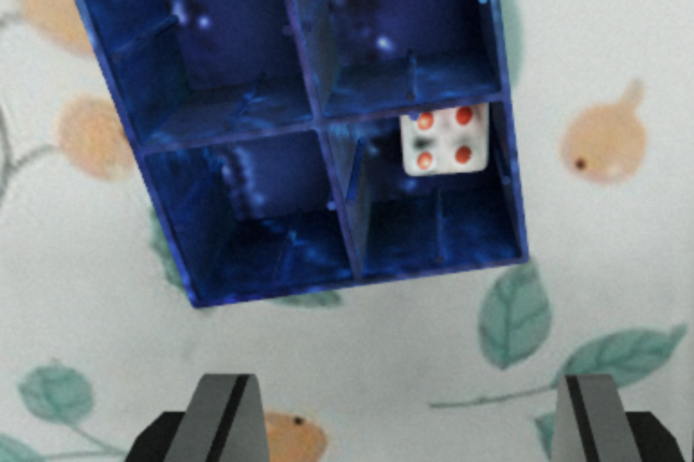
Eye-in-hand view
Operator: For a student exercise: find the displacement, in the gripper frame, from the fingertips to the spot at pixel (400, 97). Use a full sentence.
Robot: The hand-frame displacement from the fingertips to the spot at pixel (400, 97) is 2 millimeters to the left, 37 millimeters up and 41 millimeters forward.
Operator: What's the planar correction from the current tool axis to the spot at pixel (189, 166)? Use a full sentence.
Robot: Relative to where the gripper currently aims, the spot at pixel (189, 166) lies 43 millimeters to the left and 20 millimeters up.
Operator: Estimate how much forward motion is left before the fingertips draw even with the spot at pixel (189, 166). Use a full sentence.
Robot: The approach depth from the fingertips to the spot at pixel (189, 166) is about 52 millimeters.
